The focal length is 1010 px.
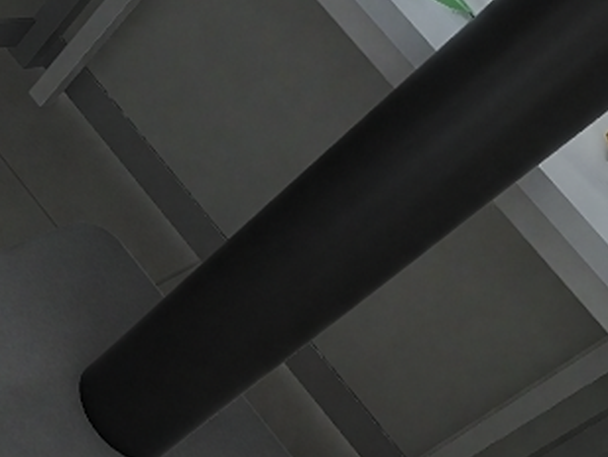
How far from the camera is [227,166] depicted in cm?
187.2

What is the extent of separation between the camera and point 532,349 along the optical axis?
1.751m

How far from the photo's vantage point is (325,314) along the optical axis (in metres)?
0.951

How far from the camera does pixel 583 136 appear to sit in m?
1.253

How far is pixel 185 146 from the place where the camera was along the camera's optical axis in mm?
1892

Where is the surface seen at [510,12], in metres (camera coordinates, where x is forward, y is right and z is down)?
(0.834, 0.158, -0.168)

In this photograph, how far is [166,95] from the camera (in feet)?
6.184

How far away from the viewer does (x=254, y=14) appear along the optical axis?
5.889ft

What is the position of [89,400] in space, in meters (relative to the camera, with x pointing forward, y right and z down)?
(1.042, -0.226, 0.183)

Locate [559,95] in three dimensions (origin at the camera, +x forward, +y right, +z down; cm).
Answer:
(82.7, 19.4, -10.2)

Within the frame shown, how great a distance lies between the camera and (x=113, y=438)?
1.035 meters

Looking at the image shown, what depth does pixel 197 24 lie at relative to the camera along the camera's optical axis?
1.835 metres
